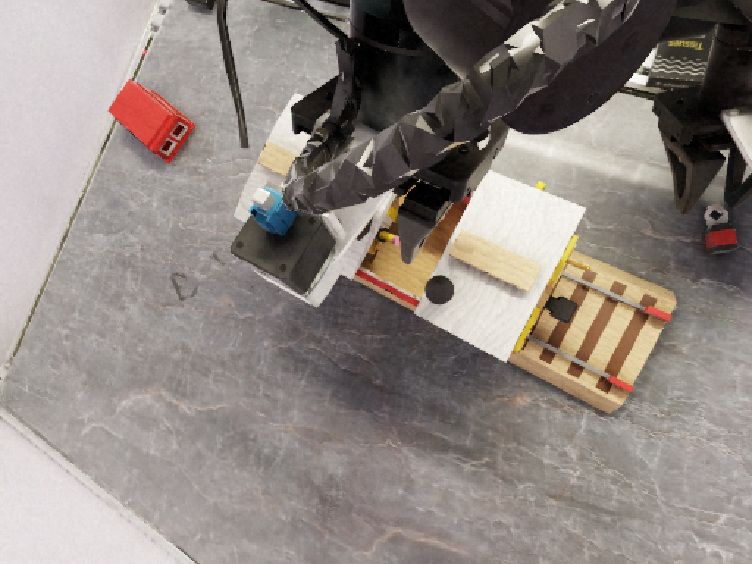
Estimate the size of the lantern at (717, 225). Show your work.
Physical size ≈ 4.8 cm
Edges: (714, 204), (723, 252)
Size in the image = √((723 − 714)² + (252 − 204)²) = 49 px
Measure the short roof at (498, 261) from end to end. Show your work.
Physical size ≈ 11.9 cm
Edges: (458, 337), (536, 189)
Size in the image = √((536 − 458)² + (337 − 189)²) = 167 px
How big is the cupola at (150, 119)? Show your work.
Physical size ≈ 10.7 cm
Edges: (118, 94), (181, 144)
Size in the image = √((181 − 118)² + (144 − 94)²) = 80 px
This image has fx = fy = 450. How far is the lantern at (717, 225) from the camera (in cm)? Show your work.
Depth = focal length × physical size ÷ size in the image = 450 × 4.8 ÷ 49 = 44.1 cm
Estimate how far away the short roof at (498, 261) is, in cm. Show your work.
Depth = focal length × physical size ÷ size in the image = 450 × 11.9 ÷ 167 = 32.1 cm
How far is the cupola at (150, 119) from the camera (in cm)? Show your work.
Depth = focal length × physical size ÷ size in the image = 450 × 10.7 ÷ 80 = 60.2 cm
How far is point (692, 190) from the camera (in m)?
0.373
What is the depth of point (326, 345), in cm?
54.4
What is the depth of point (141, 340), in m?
0.629
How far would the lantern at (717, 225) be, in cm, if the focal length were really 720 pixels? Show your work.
Depth = focal length × physical size ÷ size in the image = 720 × 4.8 ÷ 49 = 70.5 cm
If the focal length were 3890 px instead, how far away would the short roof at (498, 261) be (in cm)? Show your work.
Depth = focal length × physical size ÷ size in the image = 3890 × 11.9 ÷ 167 = 277.2 cm
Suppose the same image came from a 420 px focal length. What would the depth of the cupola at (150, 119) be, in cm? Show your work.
Depth = focal length × physical size ÷ size in the image = 420 × 10.7 ÷ 80 = 56.2 cm
